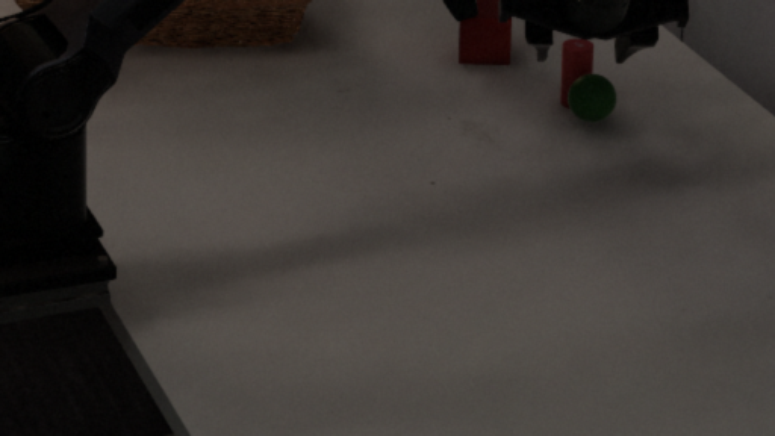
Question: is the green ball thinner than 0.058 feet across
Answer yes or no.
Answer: no

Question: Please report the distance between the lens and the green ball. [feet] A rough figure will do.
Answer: 7 feet

